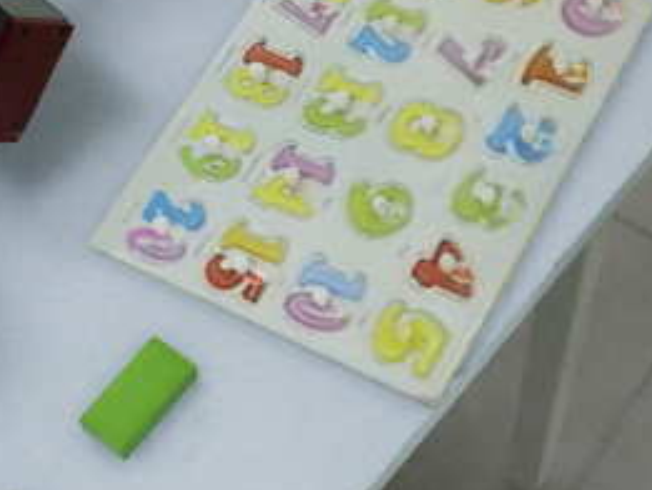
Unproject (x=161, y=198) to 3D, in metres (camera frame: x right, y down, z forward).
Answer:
(-0.092, -0.026, 0.856)

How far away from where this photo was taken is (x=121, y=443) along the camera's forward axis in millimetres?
776

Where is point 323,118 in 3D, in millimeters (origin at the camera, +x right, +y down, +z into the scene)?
(-1, -72, 877)

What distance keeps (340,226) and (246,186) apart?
0.059 meters

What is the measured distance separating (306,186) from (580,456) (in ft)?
2.604

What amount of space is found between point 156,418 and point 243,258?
98 mm

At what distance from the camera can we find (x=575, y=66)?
887 millimetres

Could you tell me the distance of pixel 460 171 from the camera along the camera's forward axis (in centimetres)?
85.6

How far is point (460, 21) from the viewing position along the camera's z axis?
0.906 meters

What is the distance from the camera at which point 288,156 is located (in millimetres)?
866

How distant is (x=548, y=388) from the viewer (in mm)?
1319

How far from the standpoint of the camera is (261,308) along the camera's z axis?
0.820 metres

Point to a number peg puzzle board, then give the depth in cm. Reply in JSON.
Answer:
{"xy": [373, 256], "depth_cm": 83.2}

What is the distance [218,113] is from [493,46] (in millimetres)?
164

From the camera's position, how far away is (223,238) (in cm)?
84.2
